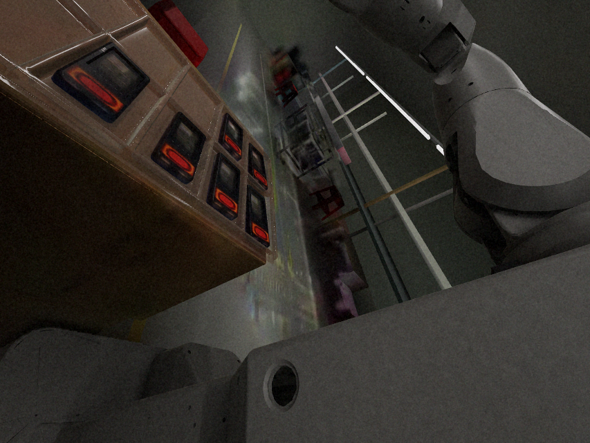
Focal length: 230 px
Compute the depth of the brown cardboard box located at (79, 208) in camera coordinates. Answer: Approximately 0.27 meters.
Compute the depth of the spot at (10, 132) in camera coordinates. Answer: Approximately 0.21 meters.
Compute the depth of the spot at (50, 302) in camera coordinates. Answer: Approximately 0.44 meters.
Compute the depth of the spot at (181, 213) in camera coordinates. Answer: Approximately 0.30 meters.
